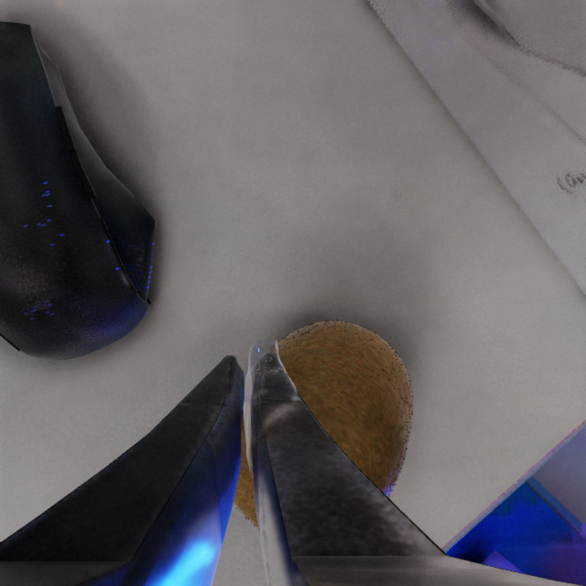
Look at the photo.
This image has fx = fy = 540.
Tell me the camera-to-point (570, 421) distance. Roughly 20cm from the viewpoint.
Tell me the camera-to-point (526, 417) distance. Roughly 20cm from the viewpoint.
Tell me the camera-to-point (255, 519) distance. Roughly 14cm from the viewpoint.
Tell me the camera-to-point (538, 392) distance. Roughly 20cm from the viewpoint.
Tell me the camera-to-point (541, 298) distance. Roughly 20cm from the viewpoint.
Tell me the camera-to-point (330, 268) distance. Roughly 20cm from the viewpoint.
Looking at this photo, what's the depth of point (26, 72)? Approximately 17cm.
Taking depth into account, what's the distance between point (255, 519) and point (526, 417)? My estimate is 11cm.
